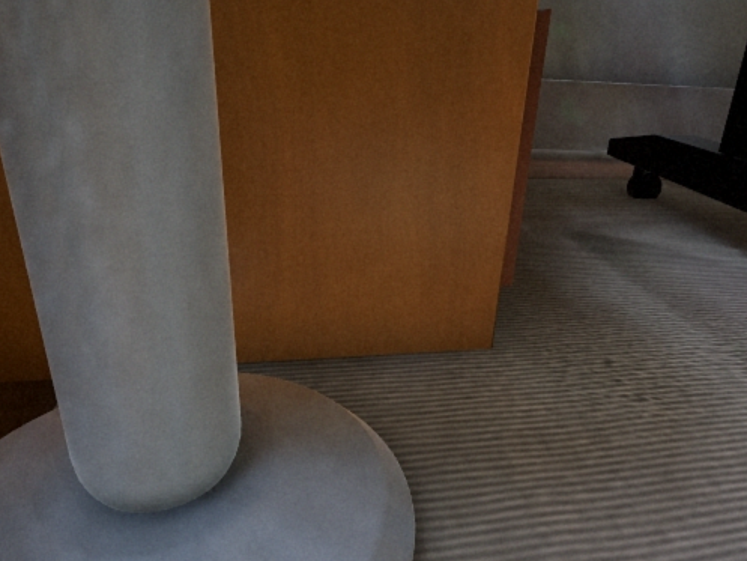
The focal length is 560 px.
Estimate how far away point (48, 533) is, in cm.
21.3
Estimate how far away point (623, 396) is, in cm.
40.3
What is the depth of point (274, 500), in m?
0.236
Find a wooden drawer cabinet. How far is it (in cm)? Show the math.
Pixel: (523, 166)
Edge pixels: (507, 285), (544, 9)
Size in pixels = sqrt((544 - 507)**2 + (285 - 9)**2) = 278 px
True size ~ 19.3 cm
Distance = focal length * true size / size in pixels = 560 * 19.3 / 278 = 38.9 cm
